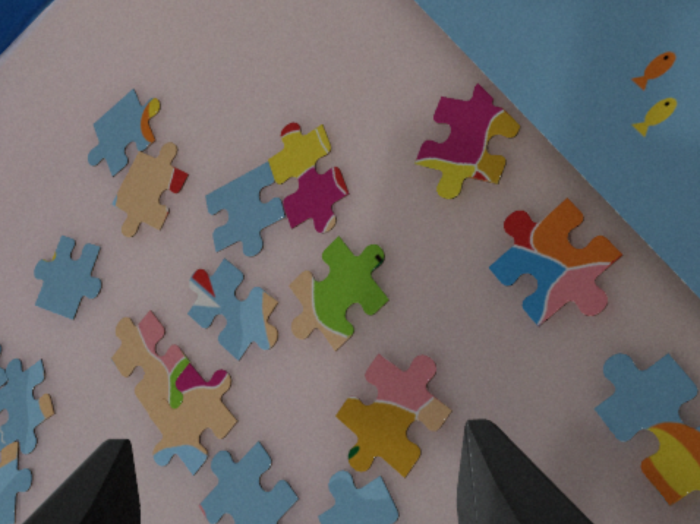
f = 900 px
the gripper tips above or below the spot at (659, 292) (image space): below
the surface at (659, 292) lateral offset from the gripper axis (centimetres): 9 to the right
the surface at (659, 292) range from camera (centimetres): 22
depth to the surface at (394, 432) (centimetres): 24
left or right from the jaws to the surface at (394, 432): right
